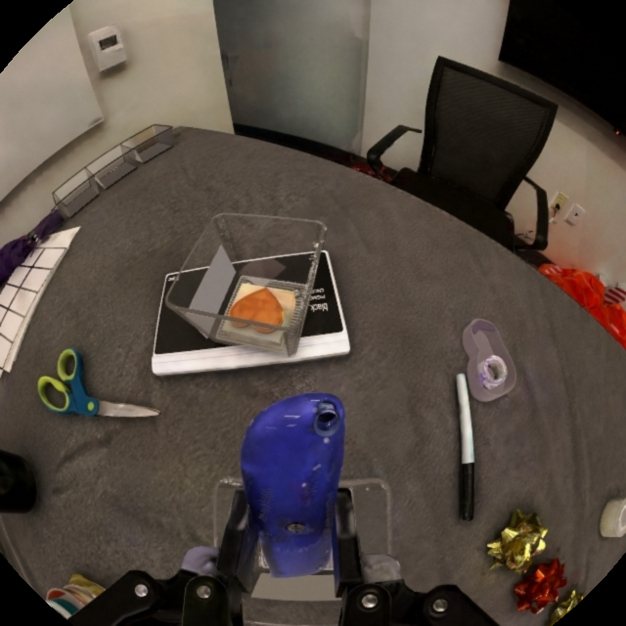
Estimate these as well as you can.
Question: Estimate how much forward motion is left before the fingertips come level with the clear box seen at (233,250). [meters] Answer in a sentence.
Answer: The forward distance from the fingertips along the gripper's axis to the clear box seen at (233,250) is 0.193 meters.

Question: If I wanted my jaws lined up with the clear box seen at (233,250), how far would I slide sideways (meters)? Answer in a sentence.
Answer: The side offset from the fingertips to the clear box seen at (233,250) works out to 0.070 meters left.

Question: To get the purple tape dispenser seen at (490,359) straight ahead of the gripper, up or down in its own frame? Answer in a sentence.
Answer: For pointing at the purple tape dispenser seen at (490,359), the required vertical shift in the gripper's frame is down.

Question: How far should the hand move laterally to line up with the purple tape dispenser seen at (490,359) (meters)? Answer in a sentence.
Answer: The left/right gap between the gripper fingers and the purple tape dispenser seen at (490,359) measures 0.179 meters right.

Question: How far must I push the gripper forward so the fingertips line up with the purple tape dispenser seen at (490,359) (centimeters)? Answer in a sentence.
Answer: Only counting the approach direction, the purple tape dispenser seen at (490,359) is forward of the fingertip plane by 13.7 centimeters.

